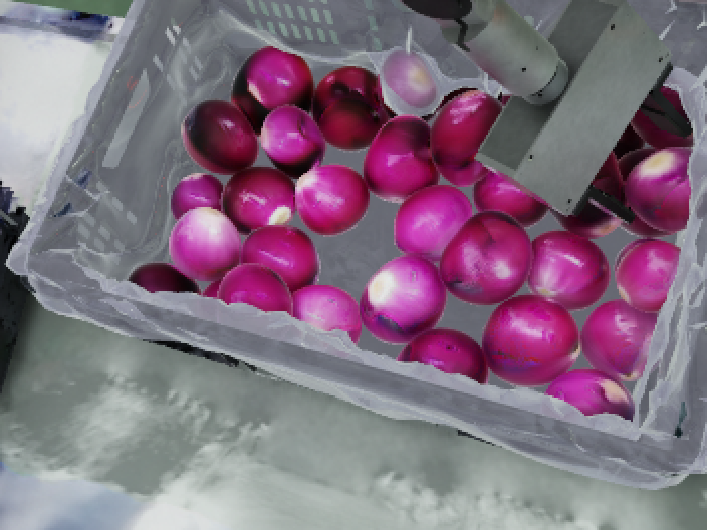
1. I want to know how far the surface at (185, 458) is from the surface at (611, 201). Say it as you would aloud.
four hundred ninety-three millimetres
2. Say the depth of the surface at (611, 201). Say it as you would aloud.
seven hundred twenty-one millimetres
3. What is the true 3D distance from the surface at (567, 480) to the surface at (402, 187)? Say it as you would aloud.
three hundred thirty millimetres
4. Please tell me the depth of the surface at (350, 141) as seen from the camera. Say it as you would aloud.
nine hundred thirty-eight millimetres
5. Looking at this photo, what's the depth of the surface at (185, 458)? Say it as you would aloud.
eight hundred eighty-seven millimetres
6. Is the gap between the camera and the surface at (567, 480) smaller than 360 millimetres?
nope
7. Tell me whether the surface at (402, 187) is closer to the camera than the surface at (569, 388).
nope
